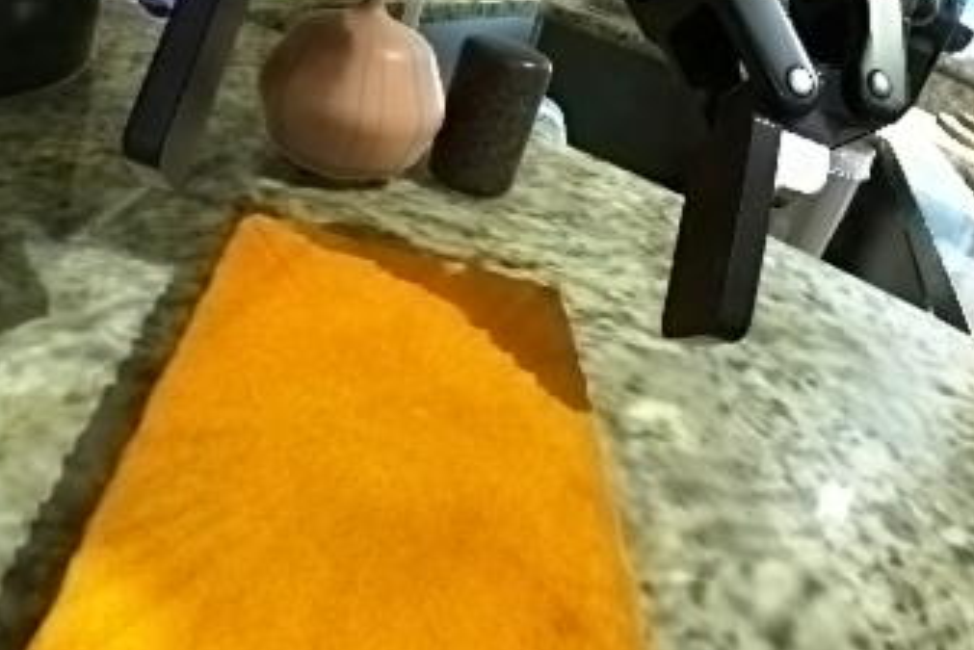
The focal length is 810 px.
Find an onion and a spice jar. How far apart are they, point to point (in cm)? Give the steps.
Onion: at (385, 99), depth ~ 22.0 cm
Spice jar: at (475, 96), depth ~ 23.9 cm
Difference across the image ~ 2.7 cm
Depth difference = 23.9 - 22.0 = 1.9 cm
Total distance = sqrt(difference across the image**2 + depth difference**2) = sqrt(2.7**2 + 1.9**2) = 3.3 cm
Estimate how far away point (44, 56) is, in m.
0.243
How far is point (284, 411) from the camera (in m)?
0.113
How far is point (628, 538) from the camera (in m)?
0.133
